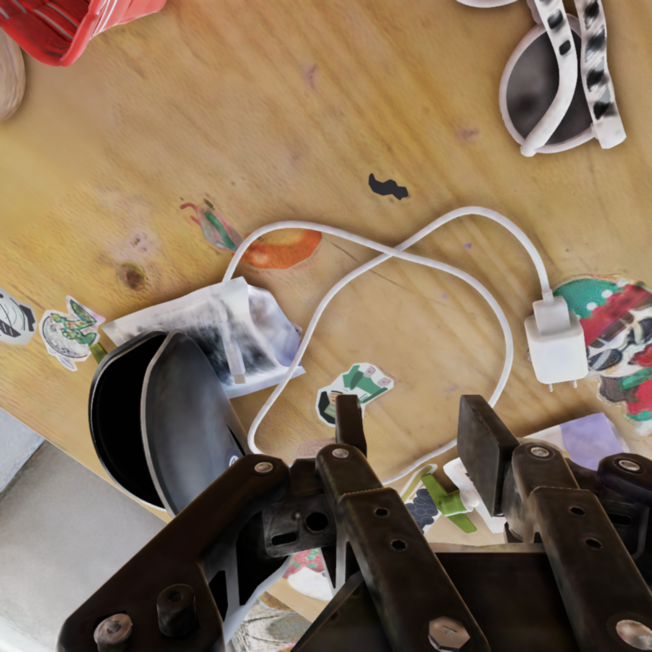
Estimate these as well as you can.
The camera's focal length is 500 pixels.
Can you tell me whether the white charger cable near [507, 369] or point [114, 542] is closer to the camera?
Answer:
It's the white charger cable near [507, 369].
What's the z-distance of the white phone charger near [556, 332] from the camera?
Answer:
I'd say 0.260 meters.
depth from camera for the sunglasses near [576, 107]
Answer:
Looks like 0.216 meters.
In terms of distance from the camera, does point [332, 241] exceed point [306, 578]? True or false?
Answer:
false
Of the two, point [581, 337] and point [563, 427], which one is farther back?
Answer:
Point [563, 427] lies farther out.
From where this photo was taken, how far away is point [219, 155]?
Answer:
0.253 meters from the camera.
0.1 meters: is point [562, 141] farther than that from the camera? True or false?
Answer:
true
